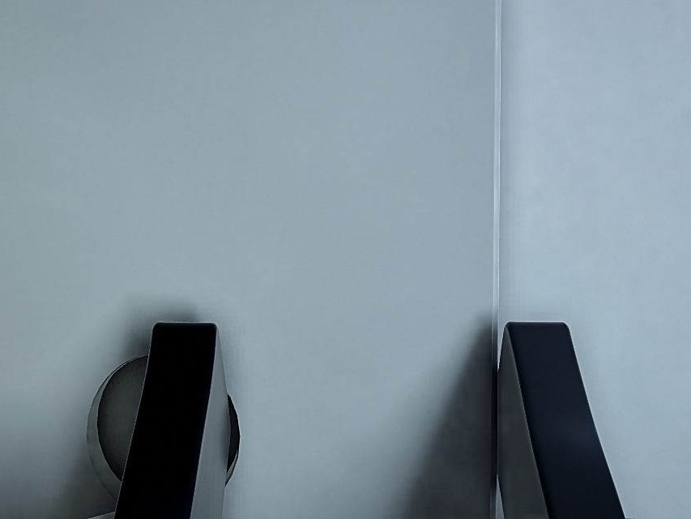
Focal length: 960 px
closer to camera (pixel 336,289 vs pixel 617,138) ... pixel 336,289
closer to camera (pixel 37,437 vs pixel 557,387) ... pixel 557,387
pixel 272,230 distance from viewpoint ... 11.6 cm
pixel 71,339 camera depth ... 12.0 cm
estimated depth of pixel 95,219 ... 11.8 cm
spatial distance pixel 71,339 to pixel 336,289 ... 3.4 cm
